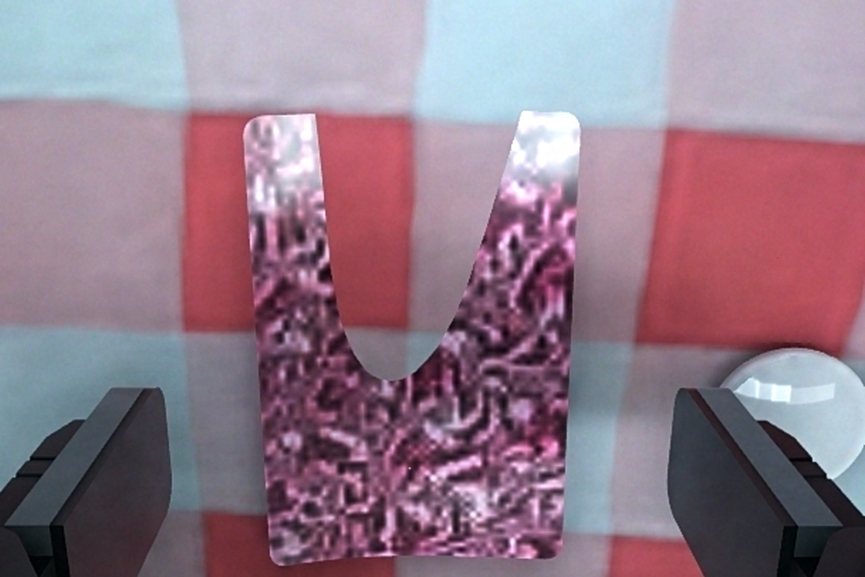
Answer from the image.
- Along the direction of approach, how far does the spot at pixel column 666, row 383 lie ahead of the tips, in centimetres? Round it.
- 2 cm
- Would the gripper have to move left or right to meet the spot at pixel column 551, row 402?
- right
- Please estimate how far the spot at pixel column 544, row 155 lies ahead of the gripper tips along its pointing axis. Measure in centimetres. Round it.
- 2 cm
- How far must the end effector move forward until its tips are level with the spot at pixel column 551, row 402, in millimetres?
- 17 mm
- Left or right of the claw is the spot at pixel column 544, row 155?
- right
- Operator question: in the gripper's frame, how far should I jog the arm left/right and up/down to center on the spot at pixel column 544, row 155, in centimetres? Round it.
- 2 cm right, 4 cm up
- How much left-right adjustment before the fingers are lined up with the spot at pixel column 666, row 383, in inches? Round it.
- 2 in right
